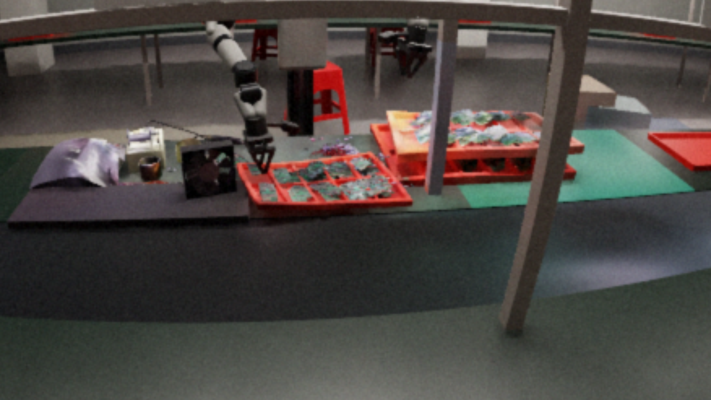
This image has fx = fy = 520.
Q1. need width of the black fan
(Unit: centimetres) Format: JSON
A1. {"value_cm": 13}

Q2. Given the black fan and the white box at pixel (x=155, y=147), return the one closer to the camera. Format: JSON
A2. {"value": "black fan"}

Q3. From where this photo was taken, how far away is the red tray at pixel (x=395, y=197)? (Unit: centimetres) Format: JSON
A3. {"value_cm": 130}

